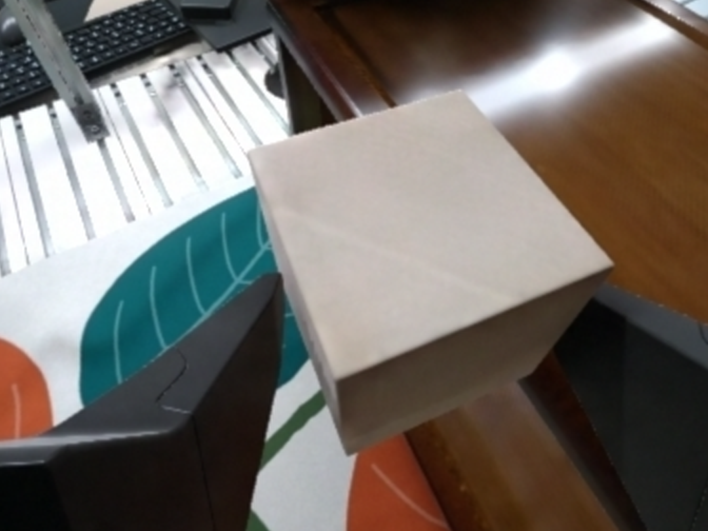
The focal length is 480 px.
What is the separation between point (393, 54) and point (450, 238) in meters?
0.162

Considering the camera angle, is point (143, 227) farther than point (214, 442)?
Yes

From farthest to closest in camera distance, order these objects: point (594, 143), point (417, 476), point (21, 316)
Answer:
1. point (21, 316)
2. point (417, 476)
3. point (594, 143)

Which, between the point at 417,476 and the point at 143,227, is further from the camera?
the point at 143,227

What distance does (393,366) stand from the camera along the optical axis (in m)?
0.073

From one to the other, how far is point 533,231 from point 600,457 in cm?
7.3

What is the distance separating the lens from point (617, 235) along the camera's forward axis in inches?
6.18

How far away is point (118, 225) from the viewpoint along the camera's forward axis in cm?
50.0

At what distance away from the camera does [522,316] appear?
0.078 m

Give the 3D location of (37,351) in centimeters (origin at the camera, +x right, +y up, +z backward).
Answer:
(-26.7, -6.9, -42.3)

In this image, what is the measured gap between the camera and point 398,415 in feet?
0.326

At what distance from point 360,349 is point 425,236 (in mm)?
22

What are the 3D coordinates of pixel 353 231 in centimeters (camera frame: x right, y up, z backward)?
(0.0, 0.6, -8.1)

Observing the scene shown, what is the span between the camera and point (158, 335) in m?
0.435

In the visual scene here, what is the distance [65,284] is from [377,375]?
0.476m

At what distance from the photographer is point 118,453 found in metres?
0.045

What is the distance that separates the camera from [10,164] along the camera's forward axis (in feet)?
1.798

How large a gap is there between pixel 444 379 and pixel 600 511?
0.330m

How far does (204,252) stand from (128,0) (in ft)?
1.860

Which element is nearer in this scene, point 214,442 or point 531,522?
point 214,442

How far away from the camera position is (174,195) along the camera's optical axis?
52.0 centimetres

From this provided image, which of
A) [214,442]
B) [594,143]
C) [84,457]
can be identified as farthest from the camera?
[594,143]

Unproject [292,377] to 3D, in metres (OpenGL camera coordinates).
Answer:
(-0.050, -0.090, -0.413)
